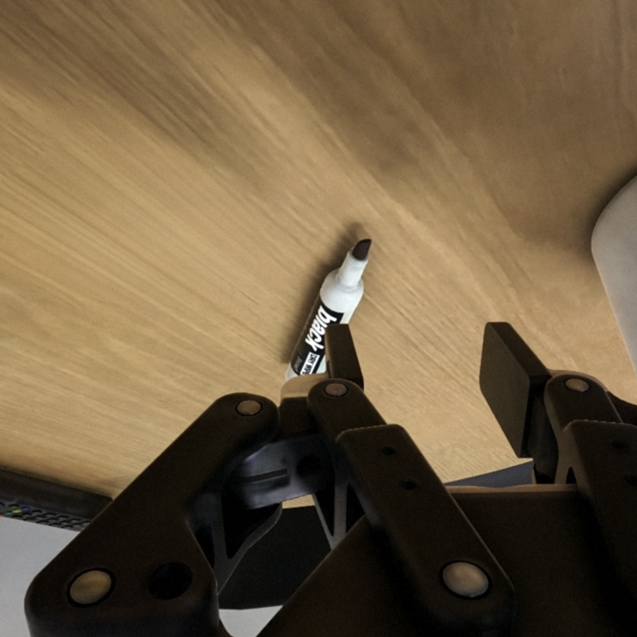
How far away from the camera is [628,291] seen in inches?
7.97

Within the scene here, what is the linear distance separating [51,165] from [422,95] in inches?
4.79

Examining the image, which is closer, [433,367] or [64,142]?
[64,142]

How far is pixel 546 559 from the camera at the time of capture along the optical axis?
8.2 cm

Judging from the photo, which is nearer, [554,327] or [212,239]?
[212,239]

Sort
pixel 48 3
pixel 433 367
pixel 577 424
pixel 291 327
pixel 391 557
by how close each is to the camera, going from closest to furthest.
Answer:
1. pixel 391 557
2. pixel 577 424
3. pixel 48 3
4. pixel 291 327
5. pixel 433 367

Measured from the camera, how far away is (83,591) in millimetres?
74

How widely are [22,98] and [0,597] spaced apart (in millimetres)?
847

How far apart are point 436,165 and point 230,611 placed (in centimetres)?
106.5

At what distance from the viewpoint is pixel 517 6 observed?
0.499 feet

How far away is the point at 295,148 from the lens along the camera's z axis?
190 mm

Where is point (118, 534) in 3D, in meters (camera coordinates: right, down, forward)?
(-0.029, 0.031, 0.083)

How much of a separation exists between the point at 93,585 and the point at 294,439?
5.0 centimetres

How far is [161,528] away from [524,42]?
0.504ft

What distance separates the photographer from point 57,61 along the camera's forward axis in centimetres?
16.0

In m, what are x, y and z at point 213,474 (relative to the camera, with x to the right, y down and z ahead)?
(-0.018, 0.026, 0.098)

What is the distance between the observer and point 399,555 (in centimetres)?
7.6

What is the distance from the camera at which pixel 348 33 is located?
0.514ft

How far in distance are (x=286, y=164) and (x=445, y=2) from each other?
0.070 m

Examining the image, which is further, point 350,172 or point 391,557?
point 350,172

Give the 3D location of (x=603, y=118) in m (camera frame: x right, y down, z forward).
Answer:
(0.090, -0.063, 0.185)

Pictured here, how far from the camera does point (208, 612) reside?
0.075m

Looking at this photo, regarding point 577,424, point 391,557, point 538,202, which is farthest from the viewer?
point 538,202
